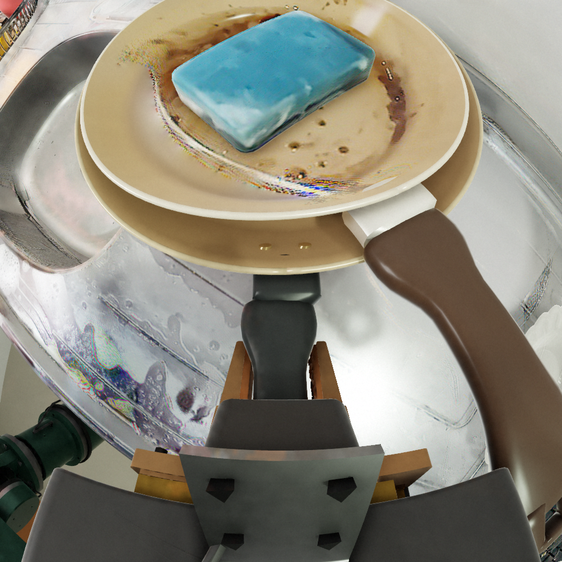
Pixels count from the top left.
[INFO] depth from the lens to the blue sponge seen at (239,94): 11.7 cm
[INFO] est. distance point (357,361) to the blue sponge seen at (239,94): 21.1 cm
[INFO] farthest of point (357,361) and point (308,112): point (357,361)
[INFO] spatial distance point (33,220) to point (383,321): 51.3 cm
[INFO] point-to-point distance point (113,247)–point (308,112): 20.2 cm
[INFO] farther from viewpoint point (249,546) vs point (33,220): point (33,220)
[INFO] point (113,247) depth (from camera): 22.7 cm
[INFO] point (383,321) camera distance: 22.6 cm
